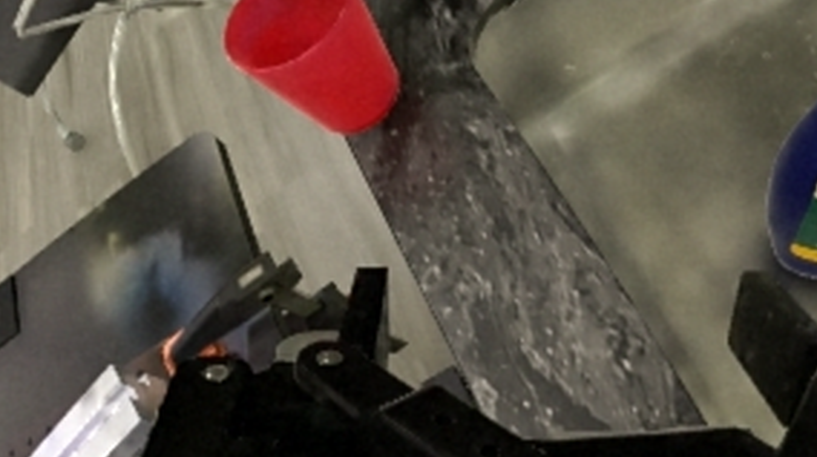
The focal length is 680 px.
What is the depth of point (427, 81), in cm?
39.1
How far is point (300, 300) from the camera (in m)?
0.432
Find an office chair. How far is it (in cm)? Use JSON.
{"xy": [53, 15], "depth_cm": 130.5}
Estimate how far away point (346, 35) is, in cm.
32.4
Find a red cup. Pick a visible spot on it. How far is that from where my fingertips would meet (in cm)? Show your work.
Where the fingertips would meet: pixel (560, 283), depth ~ 17.1 cm
Red cup: pixel (349, 87), depth ~ 35.0 cm
Forward = object depth - fingertip depth = 35.0 - 17.1 = 17.9 cm
Right of the fingertips ~ -7.3 cm
Down from the fingertips ~ -8.7 cm
Total distance = sqrt(forward**2 + right**2 + down**2) = sqrt(17.9**2 + (-7.3)**2 + (-8.7)**2) = 21.2 cm
